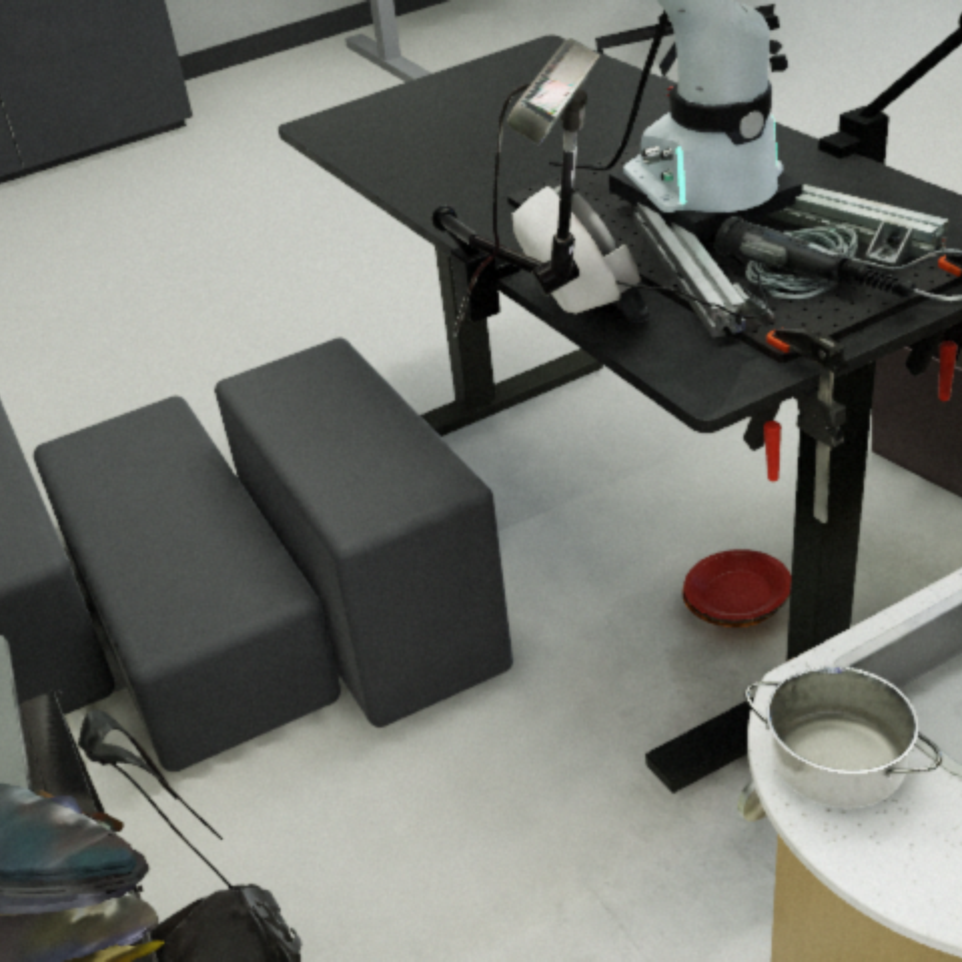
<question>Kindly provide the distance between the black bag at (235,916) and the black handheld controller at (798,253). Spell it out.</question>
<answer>one hundred two centimetres</answer>
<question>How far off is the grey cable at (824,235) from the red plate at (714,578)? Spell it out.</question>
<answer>seventy-four centimetres</answer>
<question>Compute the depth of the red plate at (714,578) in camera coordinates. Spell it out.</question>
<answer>two hundred twenty-one centimetres</answer>
